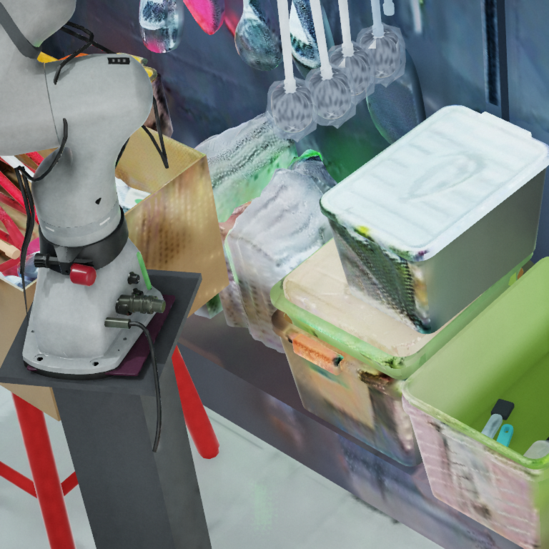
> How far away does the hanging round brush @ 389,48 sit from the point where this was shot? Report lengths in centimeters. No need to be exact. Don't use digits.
Two hundred ninety-eight centimetres.
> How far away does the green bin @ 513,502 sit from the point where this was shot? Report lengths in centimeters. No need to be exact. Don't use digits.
Two hundred eighty-four centimetres.
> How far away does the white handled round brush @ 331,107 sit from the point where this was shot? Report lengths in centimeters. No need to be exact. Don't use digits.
Two hundred ninety-two centimetres.
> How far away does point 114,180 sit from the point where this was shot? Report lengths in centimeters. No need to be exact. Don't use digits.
Two hundred forty-one centimetres.
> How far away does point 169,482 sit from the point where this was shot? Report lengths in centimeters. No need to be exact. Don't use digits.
Two hundred sixty-seven centimetres.
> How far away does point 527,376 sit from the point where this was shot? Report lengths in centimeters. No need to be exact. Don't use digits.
Three hundred thirteen centimetres.
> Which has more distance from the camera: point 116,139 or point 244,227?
Point 244,227.
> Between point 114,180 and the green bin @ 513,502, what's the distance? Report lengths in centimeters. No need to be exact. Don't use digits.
Eighty-eight centimetres.
